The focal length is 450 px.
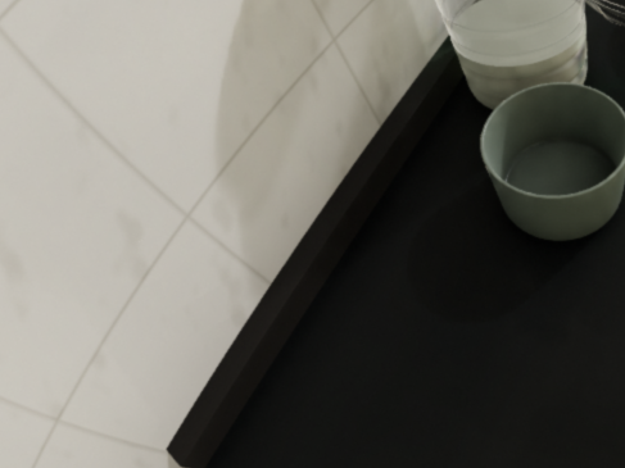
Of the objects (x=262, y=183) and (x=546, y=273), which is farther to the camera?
(x=262, y=183)

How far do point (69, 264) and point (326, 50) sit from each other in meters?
0.220

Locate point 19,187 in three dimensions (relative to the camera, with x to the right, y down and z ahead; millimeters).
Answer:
(-151, -19, 200)

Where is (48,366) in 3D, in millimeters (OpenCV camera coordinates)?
(-161, 80, 236)

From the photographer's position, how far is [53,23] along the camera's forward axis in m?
0.183

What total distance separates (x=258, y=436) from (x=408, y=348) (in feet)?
0.429

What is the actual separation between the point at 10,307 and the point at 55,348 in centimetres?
3.9

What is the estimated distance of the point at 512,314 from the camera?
26.8cm

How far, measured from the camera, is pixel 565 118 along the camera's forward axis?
0.288m

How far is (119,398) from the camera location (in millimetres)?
279

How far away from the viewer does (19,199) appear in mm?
202

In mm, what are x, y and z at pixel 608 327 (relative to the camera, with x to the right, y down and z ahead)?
(176, 61, 230)

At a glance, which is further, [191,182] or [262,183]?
[262,183]

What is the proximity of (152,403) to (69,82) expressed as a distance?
0.705ft

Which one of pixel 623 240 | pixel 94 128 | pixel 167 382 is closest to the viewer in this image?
pixel 94 128

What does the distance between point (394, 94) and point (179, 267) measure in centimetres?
22.9

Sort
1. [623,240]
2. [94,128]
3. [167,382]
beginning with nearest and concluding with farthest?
[94,128] → [623,240] → [167,382]

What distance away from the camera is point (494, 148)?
11.57 inches

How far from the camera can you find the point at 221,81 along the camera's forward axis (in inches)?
10.28

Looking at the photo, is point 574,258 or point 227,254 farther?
point 227,254

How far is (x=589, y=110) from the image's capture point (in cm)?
26.6

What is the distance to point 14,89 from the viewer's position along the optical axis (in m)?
0.182
